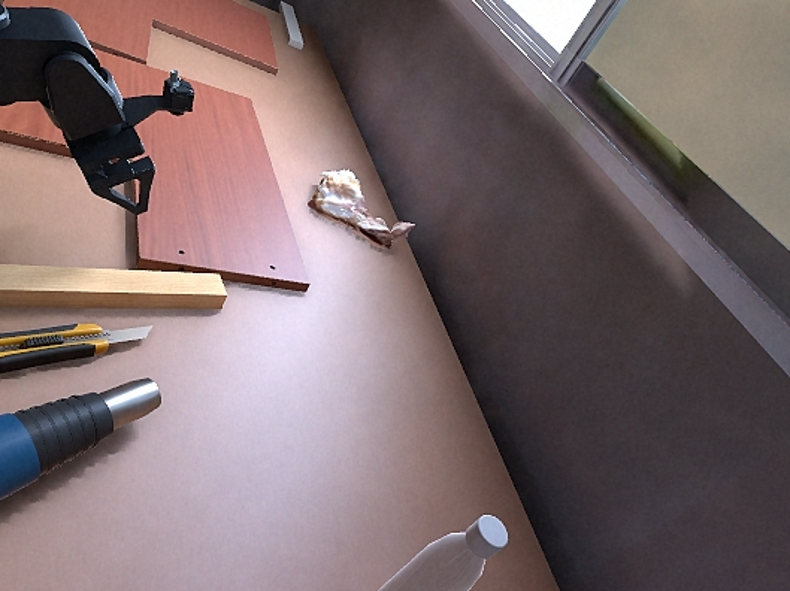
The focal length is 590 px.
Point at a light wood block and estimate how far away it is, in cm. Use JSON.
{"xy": [9, 290], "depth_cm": 60.1}
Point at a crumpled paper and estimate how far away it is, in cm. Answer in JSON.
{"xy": [338, 191], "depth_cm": 103.0}
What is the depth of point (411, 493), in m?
0.698
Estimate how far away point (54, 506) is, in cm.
50.4
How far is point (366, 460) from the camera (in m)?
0.700
